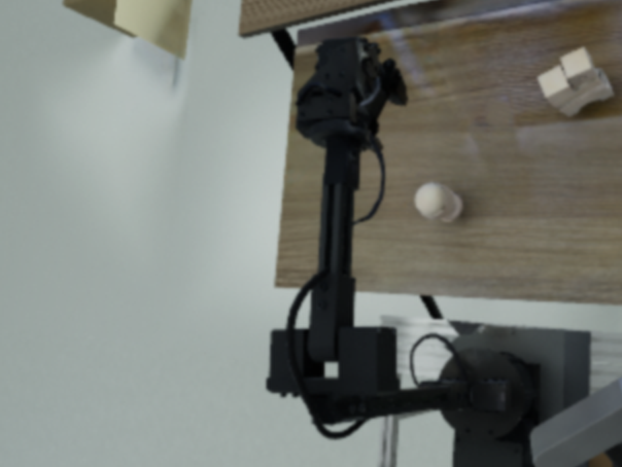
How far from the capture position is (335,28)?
3.362ft

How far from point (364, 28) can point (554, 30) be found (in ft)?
1.02

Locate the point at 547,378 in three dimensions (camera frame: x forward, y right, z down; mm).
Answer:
(750, 291, 178)

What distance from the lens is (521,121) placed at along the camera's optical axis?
31.96 inches

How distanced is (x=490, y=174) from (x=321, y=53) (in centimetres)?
37.9

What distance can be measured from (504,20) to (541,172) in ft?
0.75

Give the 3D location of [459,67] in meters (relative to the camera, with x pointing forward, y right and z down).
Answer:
(0.879, 0.215, -0.241)

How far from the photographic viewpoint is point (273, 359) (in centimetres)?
51.3

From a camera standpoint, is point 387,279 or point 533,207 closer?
point 533,207

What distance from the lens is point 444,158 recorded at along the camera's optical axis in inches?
34.51

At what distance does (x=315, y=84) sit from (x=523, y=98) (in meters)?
0.41

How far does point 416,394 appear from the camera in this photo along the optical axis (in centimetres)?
57.6

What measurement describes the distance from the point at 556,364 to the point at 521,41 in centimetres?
43.3

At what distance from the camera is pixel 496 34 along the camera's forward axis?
0.85 m

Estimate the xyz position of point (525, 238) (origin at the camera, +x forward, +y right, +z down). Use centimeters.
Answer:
(78.9, 28.0, 0.6)

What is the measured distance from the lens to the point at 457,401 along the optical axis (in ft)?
2.08

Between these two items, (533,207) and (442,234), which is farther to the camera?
(442,234)

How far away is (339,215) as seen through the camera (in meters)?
0.51

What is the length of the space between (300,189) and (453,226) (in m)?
0.28

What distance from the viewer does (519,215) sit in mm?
798
